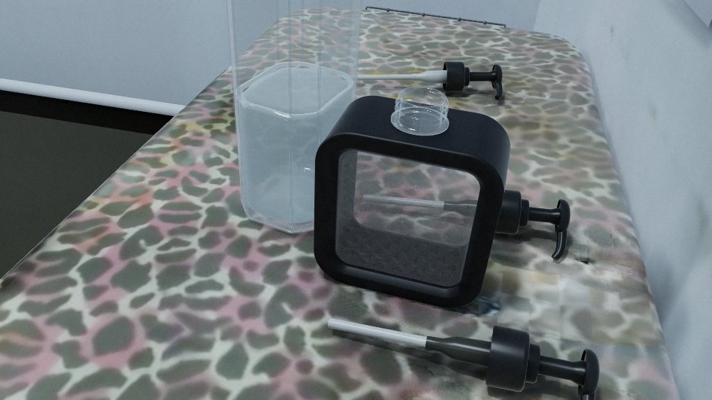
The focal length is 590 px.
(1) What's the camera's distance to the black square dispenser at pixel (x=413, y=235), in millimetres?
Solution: 332
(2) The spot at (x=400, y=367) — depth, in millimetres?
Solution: 312
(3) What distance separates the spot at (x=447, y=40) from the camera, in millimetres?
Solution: 732
